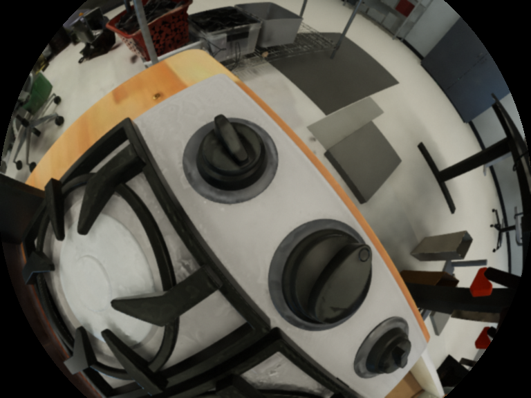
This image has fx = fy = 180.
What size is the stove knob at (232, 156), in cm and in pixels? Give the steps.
Physical size ≈ 3.3 cm
Edges: (216, 188), (248, 126)
Apparent size = √((248 - 216)² + (188 - 126)²) = 70 px
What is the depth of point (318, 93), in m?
0.90
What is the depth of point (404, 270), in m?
0.71
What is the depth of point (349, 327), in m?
0.08
